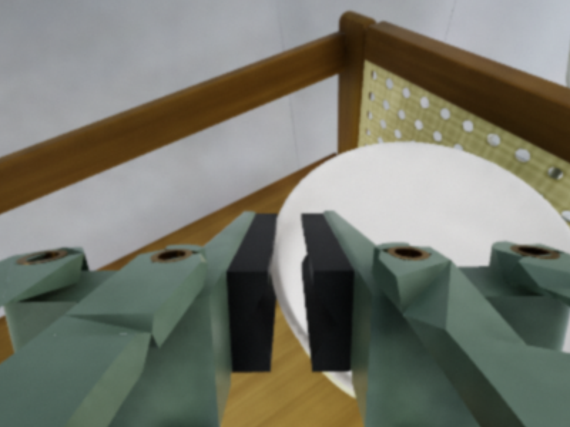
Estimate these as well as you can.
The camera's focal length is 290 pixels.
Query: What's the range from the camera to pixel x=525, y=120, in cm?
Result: 10.7 cm
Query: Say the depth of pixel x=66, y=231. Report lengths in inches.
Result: 11.0 in
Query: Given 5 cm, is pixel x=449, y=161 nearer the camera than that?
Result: No
